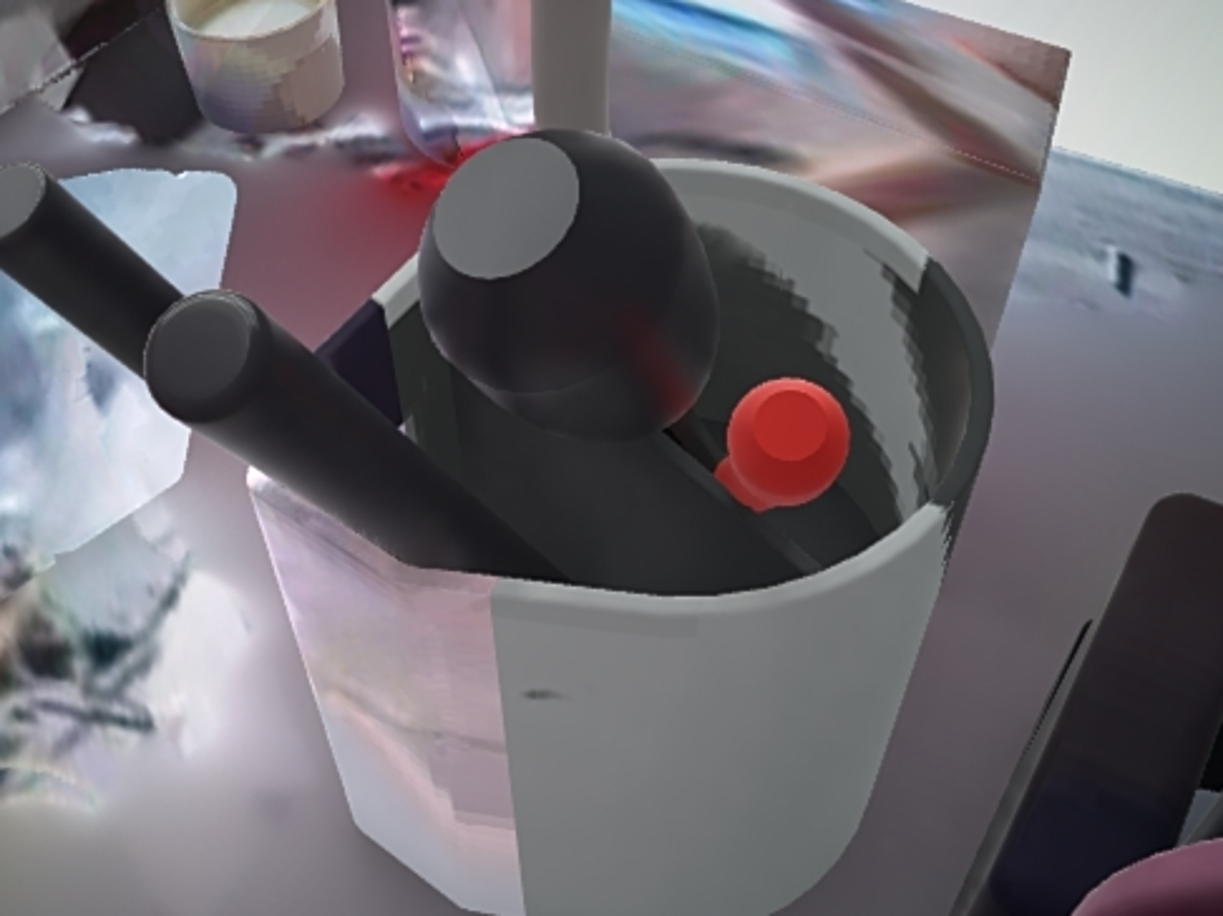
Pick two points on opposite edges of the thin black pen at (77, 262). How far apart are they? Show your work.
True size ≈ 1.2 cm
Edge pixels: (45, 304), (105, 226)
Apparent size = √((105 - 45)² + (304 - 226)²) = 98 px
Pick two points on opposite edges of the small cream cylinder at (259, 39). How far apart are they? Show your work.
True size ≈ 5.2 cm
Edge pixels: (179, 49), (336, 31)
Apparent size = √((336 - 179)² + (49 - 31)²) = 158 px
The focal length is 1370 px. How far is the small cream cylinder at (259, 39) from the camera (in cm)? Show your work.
Distance from the camera = focal length · true size / apparent size = 1370 · 5.2 / 158 = 45.1 cm
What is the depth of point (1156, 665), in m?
0.18
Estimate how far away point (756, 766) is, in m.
0.23
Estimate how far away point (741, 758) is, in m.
0.22
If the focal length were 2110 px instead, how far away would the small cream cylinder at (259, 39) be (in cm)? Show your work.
Distance from the camera = focal length · true size / apparent size = 2110 · 5.2 / 158 = 69.4 cm
